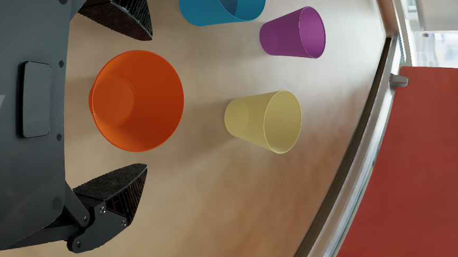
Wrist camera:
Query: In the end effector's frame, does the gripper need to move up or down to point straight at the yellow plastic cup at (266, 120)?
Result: It's down in the gripper's frame.
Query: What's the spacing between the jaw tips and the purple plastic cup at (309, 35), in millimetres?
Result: It's 290 mm.
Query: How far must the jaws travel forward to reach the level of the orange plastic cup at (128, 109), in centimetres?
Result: Roughly 5.2 cm.
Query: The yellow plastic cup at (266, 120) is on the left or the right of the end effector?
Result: My answer: right.
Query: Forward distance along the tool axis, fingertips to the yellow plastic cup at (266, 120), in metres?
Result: Close to 0.182 m.
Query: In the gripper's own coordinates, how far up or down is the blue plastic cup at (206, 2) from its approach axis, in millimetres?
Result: Move the gripper 103 mm up.
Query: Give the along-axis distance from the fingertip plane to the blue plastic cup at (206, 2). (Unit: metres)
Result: I'd say 0.050 m.
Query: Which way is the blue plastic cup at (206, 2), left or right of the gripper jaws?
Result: The blue plastic cup at (206, 2)? right.
